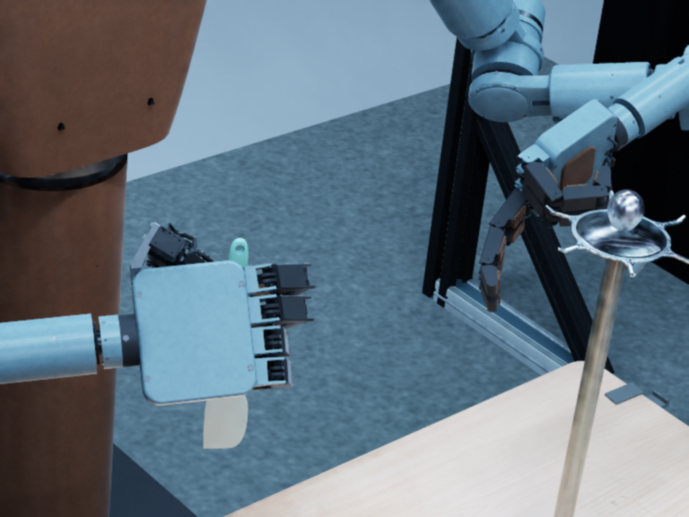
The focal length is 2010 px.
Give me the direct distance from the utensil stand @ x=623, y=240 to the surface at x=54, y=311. 2.0 ft.
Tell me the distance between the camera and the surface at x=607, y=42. 11.6 ft.
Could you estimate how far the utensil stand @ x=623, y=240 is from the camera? 5.5 ft.
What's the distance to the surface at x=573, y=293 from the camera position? 10.5 ft.
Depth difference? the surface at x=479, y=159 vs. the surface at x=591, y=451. 4.0 ft.
